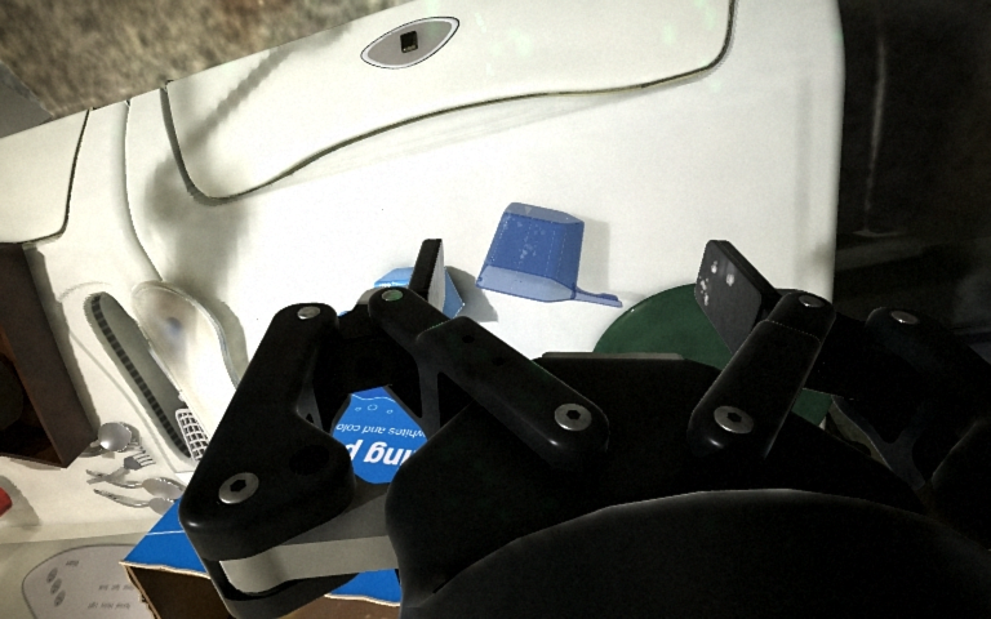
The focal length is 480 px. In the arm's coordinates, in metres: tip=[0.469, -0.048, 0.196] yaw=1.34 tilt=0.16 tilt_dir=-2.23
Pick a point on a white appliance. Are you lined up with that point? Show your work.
White appliance: at (294, 115)
Where the gripper would land: (575, 134)
Offset right in the picture ≈ -0.270 m
Offset up in the picture ≈ 0.003 m
Picture right, in the arm's axes = (cos(yaw), sin(yaw)) = (cos(1.34), sin(1.34)) = (0.229, 0.973)
Picture up, in the arm's axes = (-sin(yaw), cos(yaw)) = (-0.973, 0.229)
Move = offset right × picture right + offset up × picture up = -0.270 × (0.229, 0.973) + 0.003 × (-0.973, 0.229) = (-0.065, -0.262) m
Goal = tip + move = (0.469, -0.048) + (-0.065, -0.262) = (0.404, -0.310) m
Length of the move = √((-0.065)² + (-0.262)²) = 0.270 m
Lined up (within 0.02 m)? 0.270 ≥ 0.02, so no
